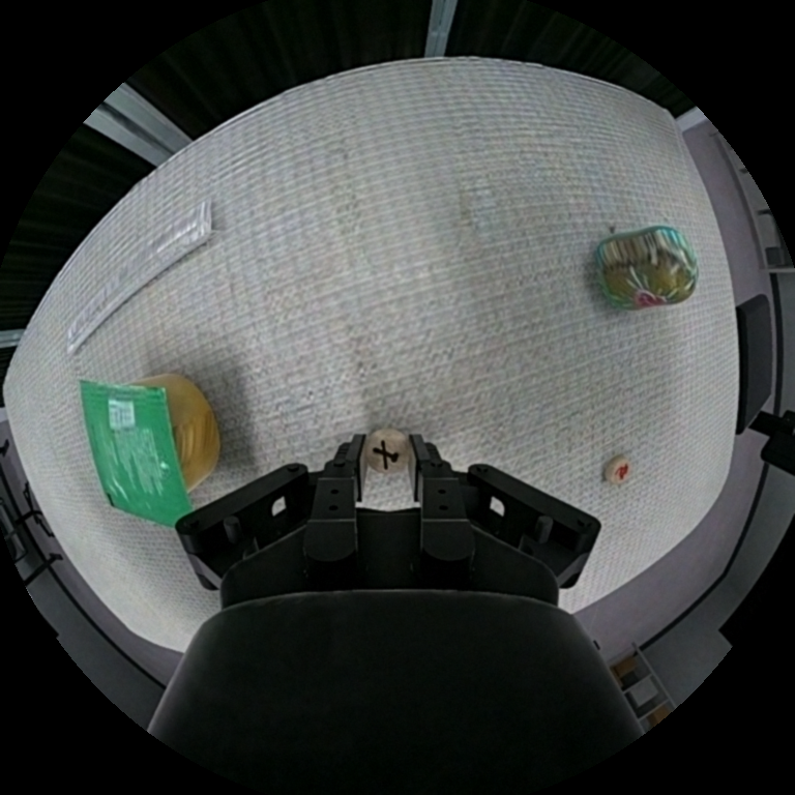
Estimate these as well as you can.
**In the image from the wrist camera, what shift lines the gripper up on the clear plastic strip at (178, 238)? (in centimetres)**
Left 14.4 centimeters, then up 14.1 centimeters

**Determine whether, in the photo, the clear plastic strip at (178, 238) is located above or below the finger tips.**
Above

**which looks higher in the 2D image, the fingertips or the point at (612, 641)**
The fingertips

